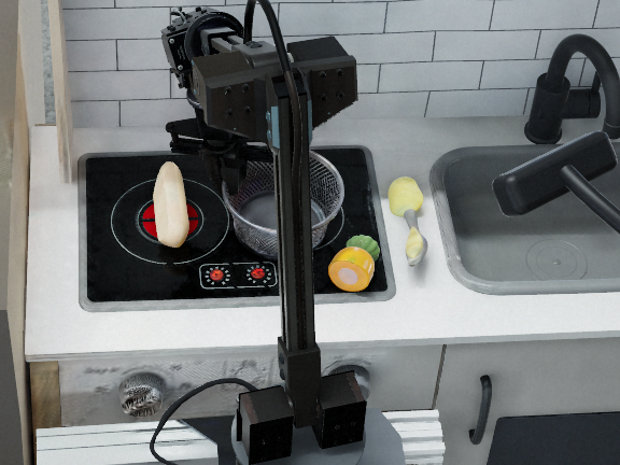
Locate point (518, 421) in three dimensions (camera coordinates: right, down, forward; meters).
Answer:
(0.195, 0.177, 1.523)

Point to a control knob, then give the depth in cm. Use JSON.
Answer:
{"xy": [135, 390], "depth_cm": 141.1}

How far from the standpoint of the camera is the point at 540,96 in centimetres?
154.5

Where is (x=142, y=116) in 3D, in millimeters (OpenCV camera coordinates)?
(-161, -111, 1562)

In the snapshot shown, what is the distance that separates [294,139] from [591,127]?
0.611 m

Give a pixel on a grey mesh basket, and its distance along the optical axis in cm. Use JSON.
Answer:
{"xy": [249, 224], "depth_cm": 141.3}

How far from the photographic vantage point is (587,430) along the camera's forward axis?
1545 mm

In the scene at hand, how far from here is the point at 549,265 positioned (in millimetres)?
1561

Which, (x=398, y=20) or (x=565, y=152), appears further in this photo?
(x=398, y=20)

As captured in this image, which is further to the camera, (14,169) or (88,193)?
(88,193)

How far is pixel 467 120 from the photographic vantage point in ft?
5.256

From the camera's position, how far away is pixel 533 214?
1.604 meters

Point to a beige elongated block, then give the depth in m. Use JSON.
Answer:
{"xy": [173, 209], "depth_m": 1.446}

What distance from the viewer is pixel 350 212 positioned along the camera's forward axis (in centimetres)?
150.1

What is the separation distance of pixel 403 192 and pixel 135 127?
0.890 ft

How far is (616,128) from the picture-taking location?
4.793ft

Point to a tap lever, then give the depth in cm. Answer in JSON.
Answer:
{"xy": [594, 89], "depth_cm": 155.4}

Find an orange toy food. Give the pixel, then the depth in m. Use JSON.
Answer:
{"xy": [347, 267], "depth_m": 1.416}

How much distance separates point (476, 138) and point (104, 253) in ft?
1.267

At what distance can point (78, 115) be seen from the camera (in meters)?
1.553

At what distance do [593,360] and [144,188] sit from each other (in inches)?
17.28

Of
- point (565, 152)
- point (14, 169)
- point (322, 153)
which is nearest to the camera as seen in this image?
point (565, 152)
